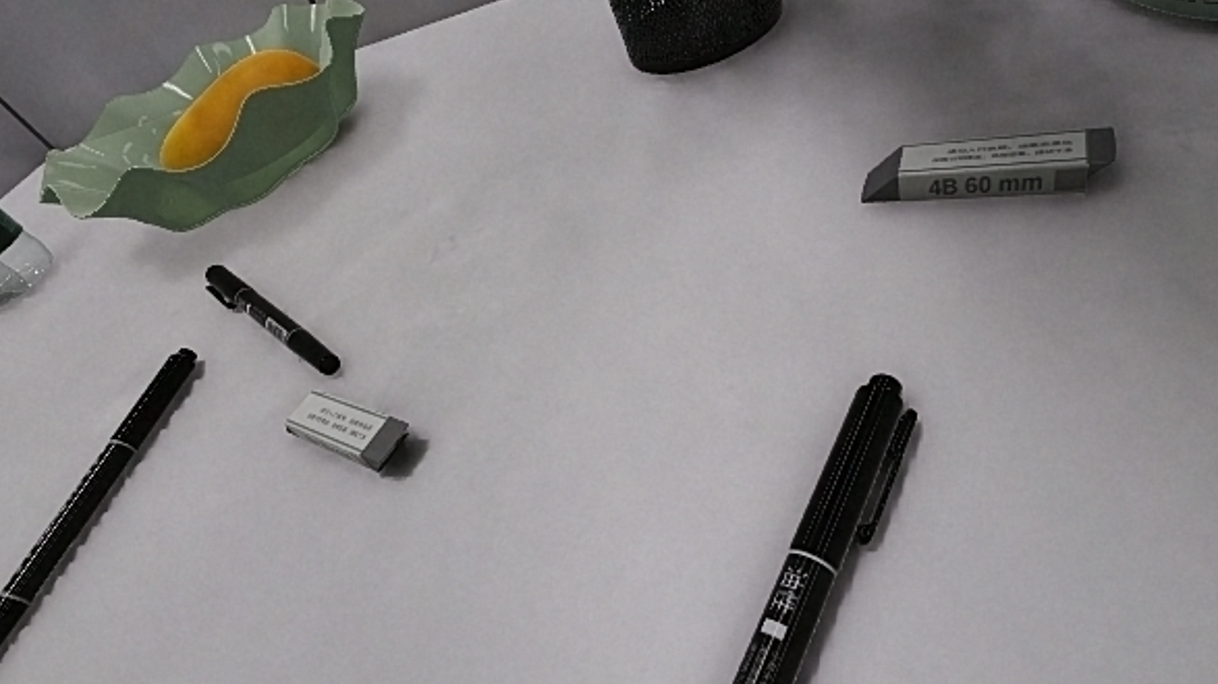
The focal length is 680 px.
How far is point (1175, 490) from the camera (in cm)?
13.4
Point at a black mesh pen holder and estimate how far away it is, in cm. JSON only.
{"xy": [696, 52], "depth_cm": 32.7}
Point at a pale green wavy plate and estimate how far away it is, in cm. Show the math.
Location: (283, 141)
Edge pixels: (75, 217), (356, 44)
Apparent span = sqrt((356 - 75)^2 + (217 - 44)^2) = 330 px
Real span: about 18.1 cm
Depth = focal length * real span / apparent span = 680 * 18.1 / 330 = 37.3 cm
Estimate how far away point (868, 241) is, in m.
0.209
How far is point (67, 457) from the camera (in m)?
0.301
